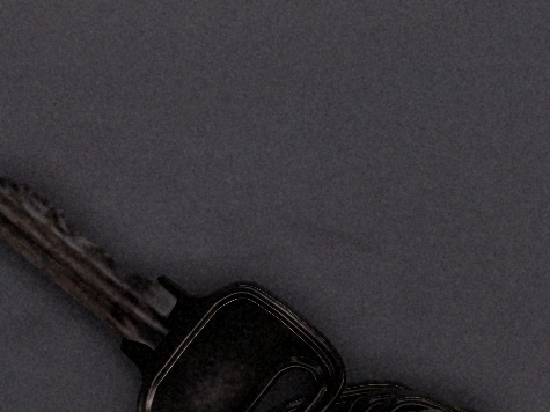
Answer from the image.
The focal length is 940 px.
Input: What depth would a depth sensor at the camera report for the surface at (339, 291)?
(1) 717 millimeters (2) 395 millimeters (3) 218 millimeters (4) 120 millimeters
Output: 4
Input: What's the camera's distance to the surface at (418, 411)?
(1) 451 millimeters (2) 224 millimeters (3) 111 millimeters (4) 55 millimeters
Output: 3
Input: is the surface at (431, 387) closer than 81 millimeters to the camera
(1) No (2) Yes
Output: 1
Input: How far apart are the surface at (501, 125) and the surface at (339, 291) in real space, point to point?
(1) 16 millimeters (2) 30 millimeters
Output: 2
Input: how far away is the surface at (295, 236) from the camera in this shot
(1) 73 millimeters (2) 120 millimeters
Output: 2
Input: Compute the depth of the surface at (227, 215) in camera coordinates.
(1) 72 millimeters (2) 121 millimeters
Output: 2
Input: what is distance between the surface at (271, 147) and the surface at (431, 387)
(1) 76 millimeters (2) 37 millimeters
Output: 2
Input: If I'm looking through this camera, how far away is the surface at (501, 125)?
(1) 120 millimeters (2) 30 millimeters (3) 60 millimeters
Output: 1
